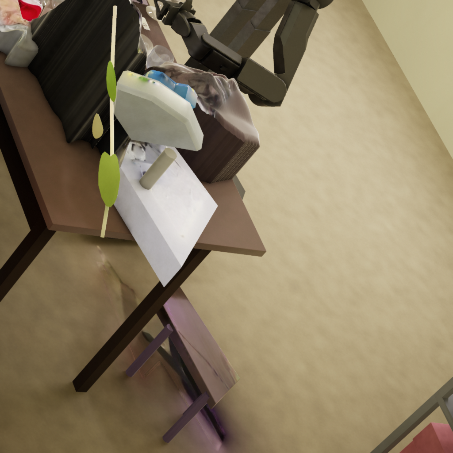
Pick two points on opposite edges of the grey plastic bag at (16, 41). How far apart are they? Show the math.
True size ≈ 12.7 cm
Edge pixels: (11, 23), (24, 67)
Size in the image = √((24 - 11)² + (67 - 23)²) = 46 px
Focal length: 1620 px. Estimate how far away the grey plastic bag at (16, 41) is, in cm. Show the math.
Depth = focal length × true size / size in the image = 1620 × 12.7 / 46 = 447.3 cm
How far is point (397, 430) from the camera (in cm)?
535.3
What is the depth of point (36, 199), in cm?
430.8
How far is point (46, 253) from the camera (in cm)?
539.9
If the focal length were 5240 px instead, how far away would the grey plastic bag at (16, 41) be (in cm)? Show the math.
Depth = focal length × true size / size in the image = 5240 × 12.7 / 46 = 1446.7 cm
